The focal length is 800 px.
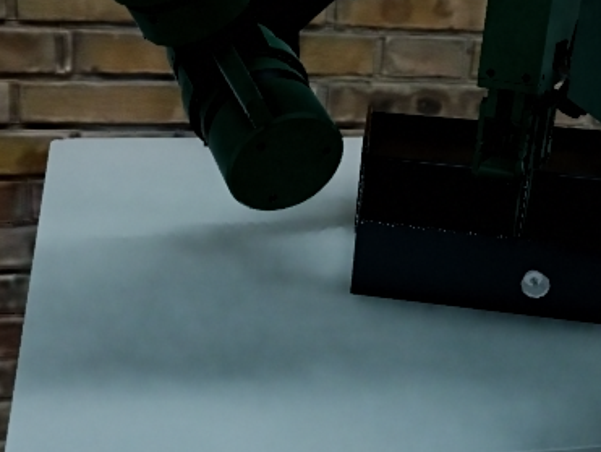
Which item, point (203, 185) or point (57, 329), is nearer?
point (57, 329)

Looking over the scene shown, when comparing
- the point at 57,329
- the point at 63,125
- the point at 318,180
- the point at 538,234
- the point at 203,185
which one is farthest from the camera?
the point at 63,125

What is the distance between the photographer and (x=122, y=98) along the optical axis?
0.912 meters

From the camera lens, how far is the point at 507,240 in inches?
21.69

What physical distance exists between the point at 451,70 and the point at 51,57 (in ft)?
1.603

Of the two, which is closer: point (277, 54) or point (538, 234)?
point (277, 54)

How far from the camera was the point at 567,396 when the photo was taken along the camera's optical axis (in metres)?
0.480

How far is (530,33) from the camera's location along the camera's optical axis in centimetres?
51.6

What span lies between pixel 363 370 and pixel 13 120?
58.4 cm

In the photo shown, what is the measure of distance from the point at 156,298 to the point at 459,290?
210mm

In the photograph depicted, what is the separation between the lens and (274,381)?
0.467 meters

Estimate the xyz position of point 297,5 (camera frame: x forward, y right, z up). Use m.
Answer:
(0.499, -0.002, 0.139)

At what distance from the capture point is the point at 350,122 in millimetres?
995

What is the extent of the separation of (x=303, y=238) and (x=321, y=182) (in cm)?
22.2

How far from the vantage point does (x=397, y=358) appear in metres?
0.503

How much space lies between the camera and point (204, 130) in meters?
0.451

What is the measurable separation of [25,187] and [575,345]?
0.645m

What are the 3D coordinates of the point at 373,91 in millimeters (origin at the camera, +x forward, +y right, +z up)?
(989, 90, 167)

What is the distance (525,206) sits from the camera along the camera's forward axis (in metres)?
0.609

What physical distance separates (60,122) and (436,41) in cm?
46.7

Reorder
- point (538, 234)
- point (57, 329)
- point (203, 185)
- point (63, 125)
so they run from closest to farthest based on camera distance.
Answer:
1. point (57, 329)
2. point (538, 234)
3. point (203, 185)
4. point (63, 125)

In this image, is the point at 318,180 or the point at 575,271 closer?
the point at 318,180

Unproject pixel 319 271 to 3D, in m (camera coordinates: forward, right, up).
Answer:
(0.615, 0.014, -0.034)
